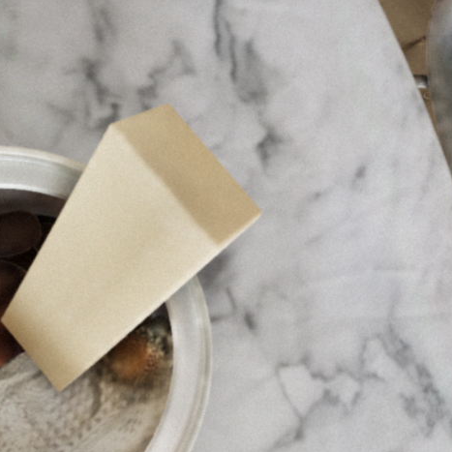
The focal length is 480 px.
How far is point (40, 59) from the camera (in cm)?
16.3
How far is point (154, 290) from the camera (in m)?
0.082
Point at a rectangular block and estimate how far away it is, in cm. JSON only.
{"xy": [82, 292], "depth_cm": 9.5}
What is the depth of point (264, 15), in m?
0.185
